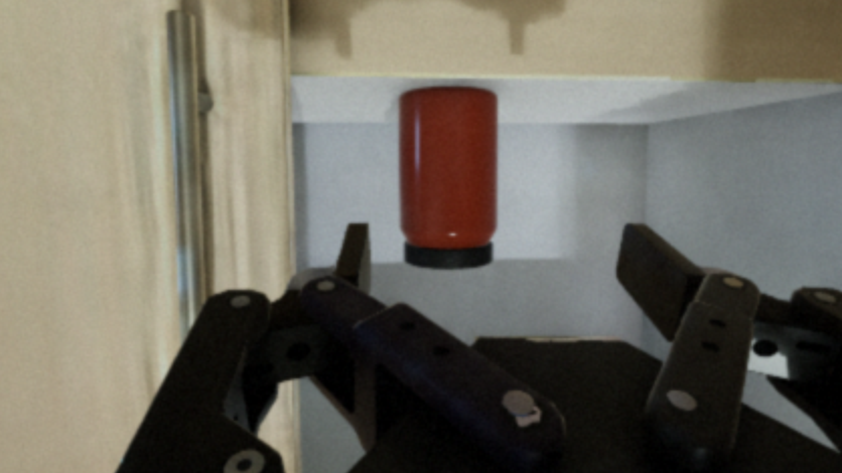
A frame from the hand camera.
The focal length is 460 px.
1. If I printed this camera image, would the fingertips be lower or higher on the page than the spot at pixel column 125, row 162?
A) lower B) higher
A)
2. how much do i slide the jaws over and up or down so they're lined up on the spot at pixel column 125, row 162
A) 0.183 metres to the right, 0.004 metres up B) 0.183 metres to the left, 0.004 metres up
B)
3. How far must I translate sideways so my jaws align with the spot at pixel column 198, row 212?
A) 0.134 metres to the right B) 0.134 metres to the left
B)
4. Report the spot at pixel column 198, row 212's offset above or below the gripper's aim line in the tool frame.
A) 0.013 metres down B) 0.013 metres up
A)
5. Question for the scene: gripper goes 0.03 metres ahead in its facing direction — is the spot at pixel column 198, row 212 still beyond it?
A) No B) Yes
B)
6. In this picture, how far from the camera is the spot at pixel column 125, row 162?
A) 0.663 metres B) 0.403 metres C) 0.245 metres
C)
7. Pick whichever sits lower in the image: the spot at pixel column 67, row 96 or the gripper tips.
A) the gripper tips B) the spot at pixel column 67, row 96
A)
